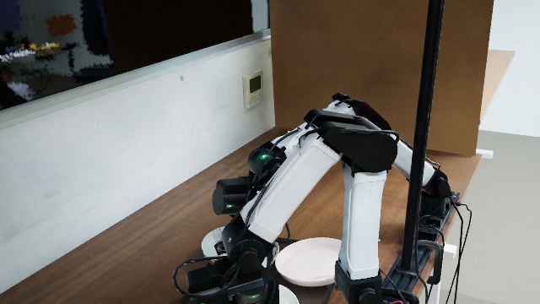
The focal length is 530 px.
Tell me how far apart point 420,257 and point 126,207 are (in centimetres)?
79.7

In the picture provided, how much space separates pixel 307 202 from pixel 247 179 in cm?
48.7

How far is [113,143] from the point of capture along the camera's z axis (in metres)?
1.395

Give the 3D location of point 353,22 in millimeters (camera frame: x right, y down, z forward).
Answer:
(292, -455, 1856)

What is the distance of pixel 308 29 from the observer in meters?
1.949

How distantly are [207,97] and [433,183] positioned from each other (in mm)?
794

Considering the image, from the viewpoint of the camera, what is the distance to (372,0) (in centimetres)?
179.4

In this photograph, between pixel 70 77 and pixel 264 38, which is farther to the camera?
pixel 264 38

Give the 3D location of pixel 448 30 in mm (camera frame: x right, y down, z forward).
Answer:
(577, -392, 1710)

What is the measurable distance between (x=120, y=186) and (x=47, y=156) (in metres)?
0.260

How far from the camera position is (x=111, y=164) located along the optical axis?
140.2cm

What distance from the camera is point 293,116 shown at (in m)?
2.124

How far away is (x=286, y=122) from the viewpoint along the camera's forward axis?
2.152m

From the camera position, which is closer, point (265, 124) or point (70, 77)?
point (70, 77)

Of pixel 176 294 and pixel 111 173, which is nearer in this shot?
pixel 176 294

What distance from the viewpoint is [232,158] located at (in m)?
1.869

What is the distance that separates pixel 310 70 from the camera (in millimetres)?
2009

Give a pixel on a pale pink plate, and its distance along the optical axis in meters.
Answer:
(310, 265), 1.212 meters
